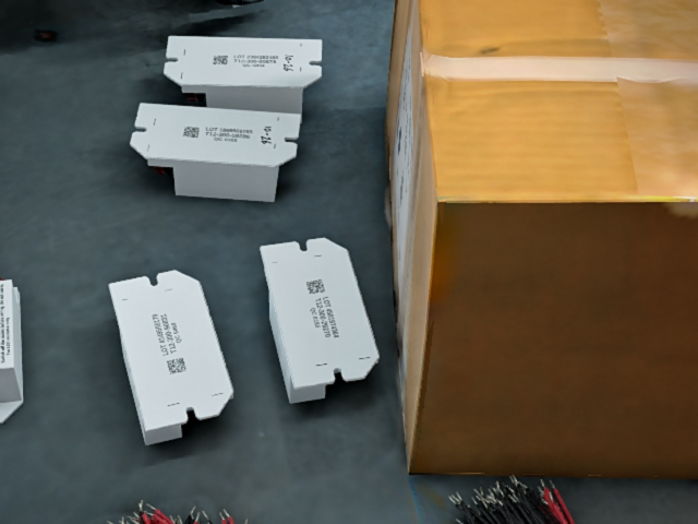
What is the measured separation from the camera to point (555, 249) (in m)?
0.469

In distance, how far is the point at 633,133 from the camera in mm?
478

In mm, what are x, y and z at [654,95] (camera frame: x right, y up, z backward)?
(113, 61, -494)

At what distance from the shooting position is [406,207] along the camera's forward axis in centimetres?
58.3

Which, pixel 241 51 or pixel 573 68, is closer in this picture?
pixel 573 68

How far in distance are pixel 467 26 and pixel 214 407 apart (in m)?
0.188

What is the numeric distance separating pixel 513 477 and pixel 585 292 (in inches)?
4.39

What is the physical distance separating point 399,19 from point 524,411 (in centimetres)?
22.4

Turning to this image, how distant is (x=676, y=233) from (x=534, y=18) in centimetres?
11.3

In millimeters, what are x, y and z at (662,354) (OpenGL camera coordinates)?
(120, -35, -514)

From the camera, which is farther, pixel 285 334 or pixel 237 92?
pixel 237 92

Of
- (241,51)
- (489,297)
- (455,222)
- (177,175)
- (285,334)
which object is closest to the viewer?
(455,222)

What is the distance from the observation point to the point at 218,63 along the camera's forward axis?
27.94 inches

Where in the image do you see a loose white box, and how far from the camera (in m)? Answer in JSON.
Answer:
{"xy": [333, 304], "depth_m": 0.602}

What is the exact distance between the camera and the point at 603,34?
1.708 feet

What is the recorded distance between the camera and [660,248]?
47.1 cm

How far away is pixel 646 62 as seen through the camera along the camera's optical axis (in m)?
0.507

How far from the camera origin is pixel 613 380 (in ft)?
1.725
